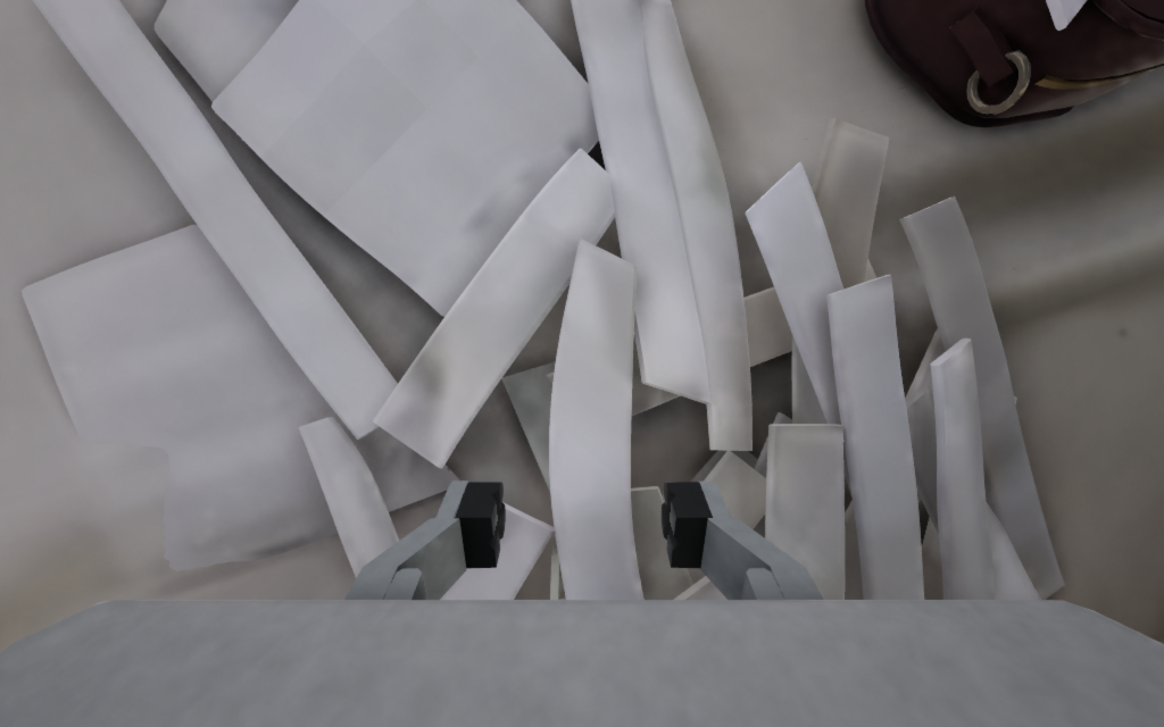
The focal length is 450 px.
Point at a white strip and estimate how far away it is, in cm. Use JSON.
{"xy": [606, 431], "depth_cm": 16.0}
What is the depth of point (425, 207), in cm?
19.0
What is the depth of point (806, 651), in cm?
7.3
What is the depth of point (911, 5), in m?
0.206
